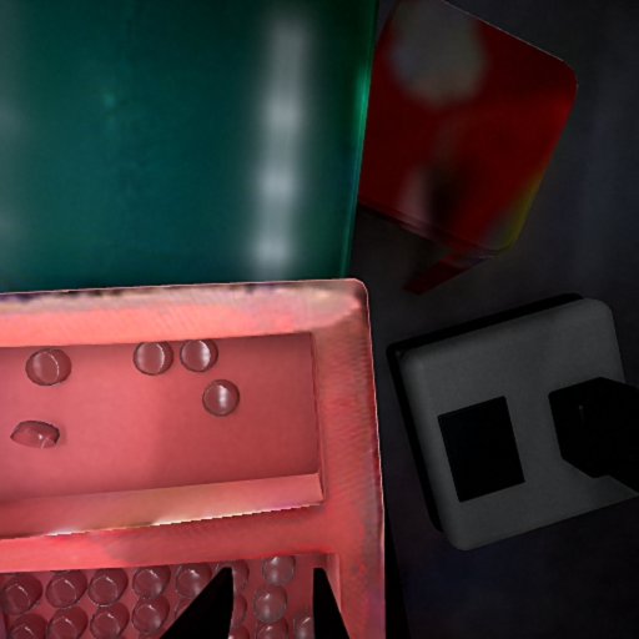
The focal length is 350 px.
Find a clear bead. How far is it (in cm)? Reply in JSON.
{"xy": [197, 350], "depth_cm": 13.4}
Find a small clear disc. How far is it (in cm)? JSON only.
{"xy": [221, 401], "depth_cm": 13.7}
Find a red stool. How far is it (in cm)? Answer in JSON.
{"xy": [454, 160], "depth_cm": 47.2}
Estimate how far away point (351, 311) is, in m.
0.121
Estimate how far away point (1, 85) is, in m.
0.132
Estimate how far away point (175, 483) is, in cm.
14.4
